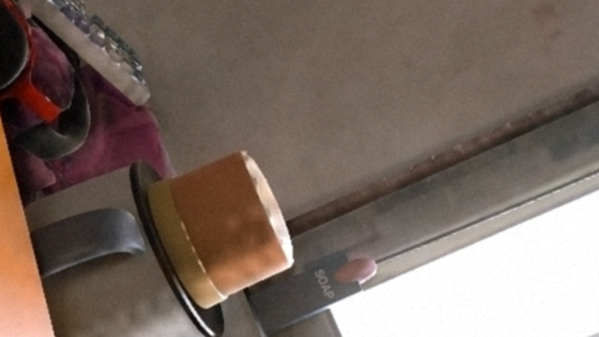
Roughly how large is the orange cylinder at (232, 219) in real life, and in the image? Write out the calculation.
Actual size: about 10.5 cm
Edges: (207, 164), (260, 280)
Apparent size = sqrt((260 - 207)^2 + (280 - 164)^2) = 128 px
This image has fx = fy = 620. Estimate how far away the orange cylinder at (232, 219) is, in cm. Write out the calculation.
Distance = focal length * actual size / apparent size = 620 * 10.5 / 128 = 50.9 cm
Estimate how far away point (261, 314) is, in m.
0.69
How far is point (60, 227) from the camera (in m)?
0.42
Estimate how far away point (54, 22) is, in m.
0.63
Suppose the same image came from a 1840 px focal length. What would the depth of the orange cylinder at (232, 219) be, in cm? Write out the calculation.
Distance = focal length * actual size / apparent size = 1840 * 10.5 / 128 = 150.9 cm
